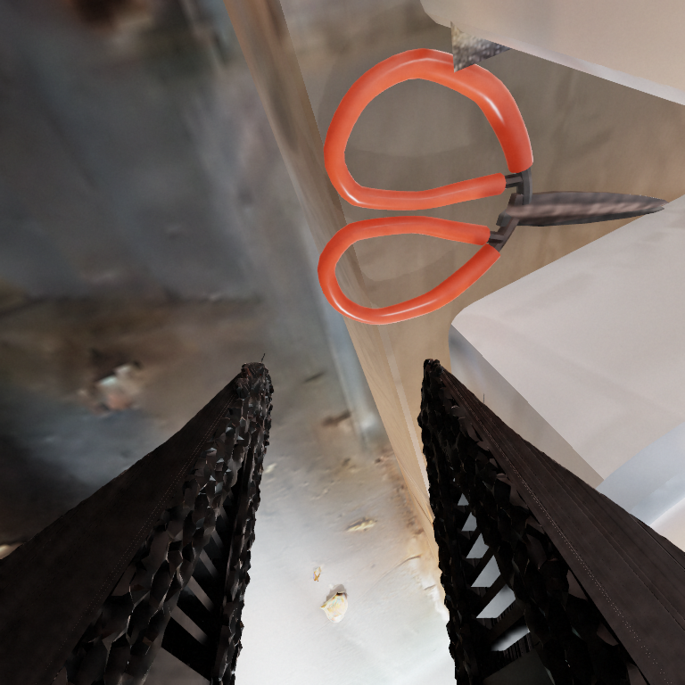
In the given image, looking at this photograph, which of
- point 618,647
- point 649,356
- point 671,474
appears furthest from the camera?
point 649,356

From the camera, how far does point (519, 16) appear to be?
83mm

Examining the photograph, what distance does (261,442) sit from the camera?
0.091m

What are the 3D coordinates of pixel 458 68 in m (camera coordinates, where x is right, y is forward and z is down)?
(0.038, 0.122, -0.091)

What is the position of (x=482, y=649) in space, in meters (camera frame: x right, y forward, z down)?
(0.027, 0.070, 0.059)

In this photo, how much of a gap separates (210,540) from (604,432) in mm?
131

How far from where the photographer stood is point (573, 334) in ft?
0.553

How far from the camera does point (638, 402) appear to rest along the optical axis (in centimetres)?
13.2

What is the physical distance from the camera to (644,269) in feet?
0.621

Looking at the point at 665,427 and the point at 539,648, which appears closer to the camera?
the point at 539,648

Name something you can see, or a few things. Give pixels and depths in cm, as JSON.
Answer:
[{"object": "small pale scrap", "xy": [333, 606], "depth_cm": 57.0}, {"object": "red handled shears", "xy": [441, 67], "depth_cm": 12.7}]

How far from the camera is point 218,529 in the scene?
3.12 inches

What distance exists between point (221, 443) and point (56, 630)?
1.29 inches

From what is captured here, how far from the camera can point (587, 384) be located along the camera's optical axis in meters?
0.145

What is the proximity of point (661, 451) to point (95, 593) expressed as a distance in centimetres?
13.2

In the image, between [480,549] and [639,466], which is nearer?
[480,549]

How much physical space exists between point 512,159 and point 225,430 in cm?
16.6

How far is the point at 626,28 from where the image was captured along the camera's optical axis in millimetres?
62
